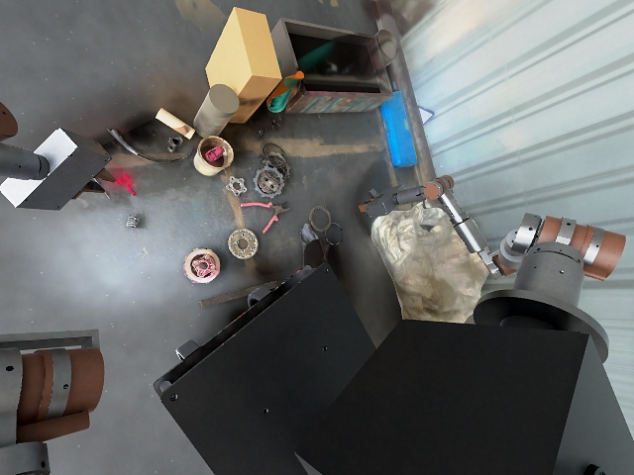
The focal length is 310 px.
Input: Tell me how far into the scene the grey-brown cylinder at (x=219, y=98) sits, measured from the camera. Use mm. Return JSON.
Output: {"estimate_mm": 919}
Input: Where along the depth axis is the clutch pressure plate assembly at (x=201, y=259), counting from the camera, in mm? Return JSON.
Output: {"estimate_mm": 955}
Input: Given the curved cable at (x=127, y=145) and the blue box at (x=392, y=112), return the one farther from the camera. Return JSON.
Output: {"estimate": "blue box"}
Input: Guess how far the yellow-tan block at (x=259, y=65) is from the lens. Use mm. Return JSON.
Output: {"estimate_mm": 888}
